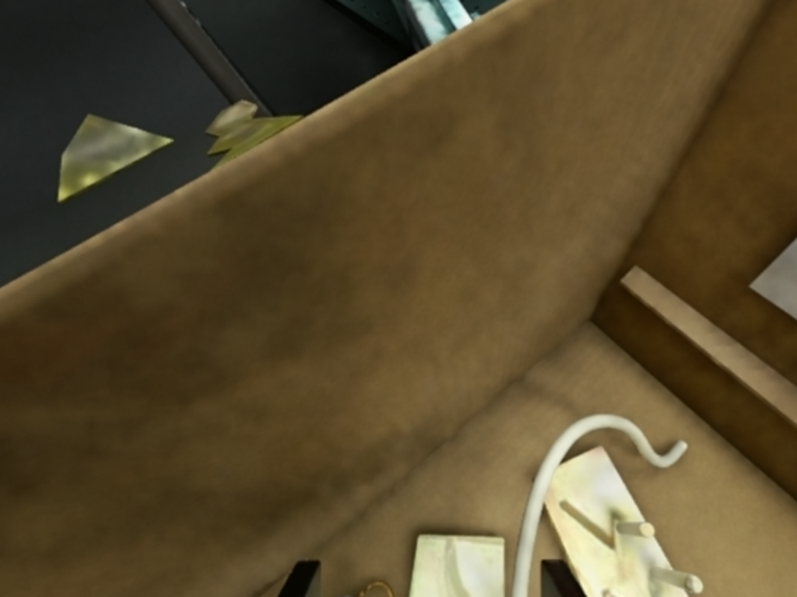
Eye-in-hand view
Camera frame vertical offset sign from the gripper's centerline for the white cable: down
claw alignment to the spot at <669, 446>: right 6.5 inches, up 0.1 inches
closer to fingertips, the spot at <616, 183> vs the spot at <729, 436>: the spot at <616, 183>
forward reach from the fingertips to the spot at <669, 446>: 5.4 inches
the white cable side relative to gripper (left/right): right
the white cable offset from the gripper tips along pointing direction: 1.2 inches
